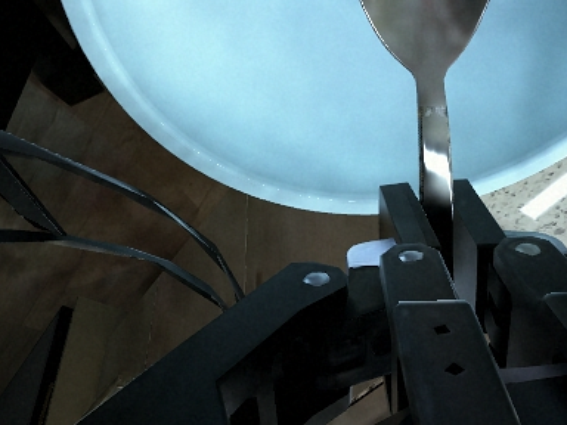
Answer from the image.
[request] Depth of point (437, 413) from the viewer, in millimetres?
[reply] Depth: 79 mm.
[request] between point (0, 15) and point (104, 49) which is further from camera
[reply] Point (0, 15) is farther.
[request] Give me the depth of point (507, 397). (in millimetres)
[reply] I'd estimate 81 mm.
